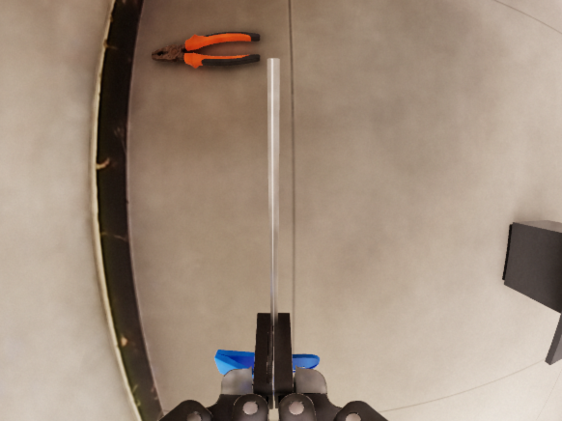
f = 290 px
How much more distant from the viewpoint is the spot at (557, 246) than the spot at (276, 264)? [cm] Round it. Use a full sentence.
Relative to the spot at (276, 264), the spot at (557, 246) is further back by 18 cm.
As seen in the photo, which lies farther from the camera: the spot at (277, 379) or the spot at (231, 36)? Use a full sentence.
Between the spot at (277, 379) and the spot at (231, 36), the greater distance from the camera belongs to the spot at (231, 36).
what depth is the spot at (269, 110) at
[cm] Round it. Use a full sentence.
From the viewpoint of this photo, the spot at (269, 110) is 7 cm away.
